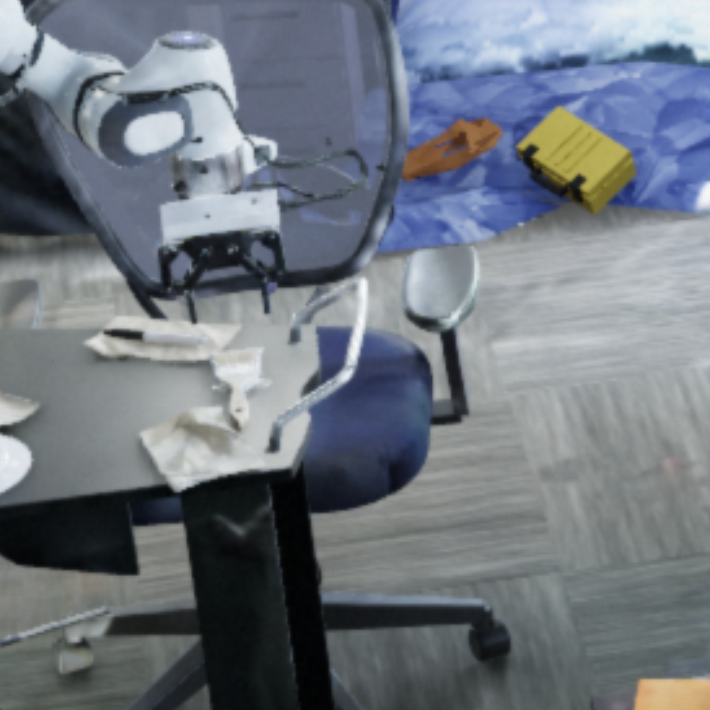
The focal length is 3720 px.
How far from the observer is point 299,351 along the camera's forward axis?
4427mm

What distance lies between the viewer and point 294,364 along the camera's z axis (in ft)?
14.422

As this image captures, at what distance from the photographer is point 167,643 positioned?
17.377 feet

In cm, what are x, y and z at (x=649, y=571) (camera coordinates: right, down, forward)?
(42.2, 31.1, 533.1)

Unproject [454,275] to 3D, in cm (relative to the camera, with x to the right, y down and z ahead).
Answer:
(12.9, -10.3, 483.0)

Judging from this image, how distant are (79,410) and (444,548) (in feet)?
4.031

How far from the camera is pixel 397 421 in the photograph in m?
4.773

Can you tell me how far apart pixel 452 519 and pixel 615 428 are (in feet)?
1.183

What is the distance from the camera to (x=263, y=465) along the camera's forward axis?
4147 mm

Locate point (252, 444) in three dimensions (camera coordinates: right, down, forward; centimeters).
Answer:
(-11.5, 10.1, 421.3)

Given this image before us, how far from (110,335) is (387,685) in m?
0.851

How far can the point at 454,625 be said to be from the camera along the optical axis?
5.250 meters

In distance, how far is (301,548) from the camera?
15.065 ft

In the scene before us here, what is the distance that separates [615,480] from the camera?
18.375ft

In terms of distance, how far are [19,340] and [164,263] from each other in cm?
31.9

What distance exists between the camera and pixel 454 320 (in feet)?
15.442

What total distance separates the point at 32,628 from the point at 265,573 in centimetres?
121.9
